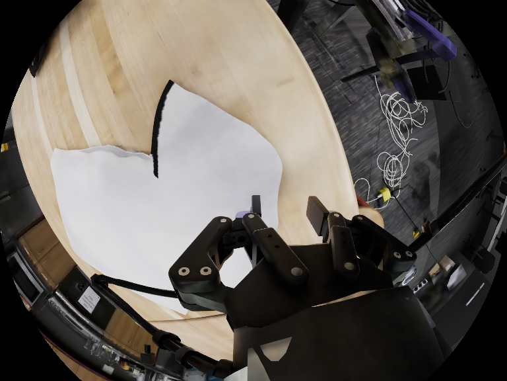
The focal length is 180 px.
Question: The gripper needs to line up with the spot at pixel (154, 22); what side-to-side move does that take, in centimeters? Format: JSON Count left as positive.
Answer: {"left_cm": 14.2}

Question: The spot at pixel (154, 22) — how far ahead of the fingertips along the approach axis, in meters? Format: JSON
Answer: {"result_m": 0.028}

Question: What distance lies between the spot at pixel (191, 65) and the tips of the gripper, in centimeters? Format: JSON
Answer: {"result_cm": 16.9}

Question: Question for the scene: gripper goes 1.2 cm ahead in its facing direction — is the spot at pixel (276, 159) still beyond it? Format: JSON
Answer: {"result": true}

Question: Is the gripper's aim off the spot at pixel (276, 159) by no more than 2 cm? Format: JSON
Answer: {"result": false}

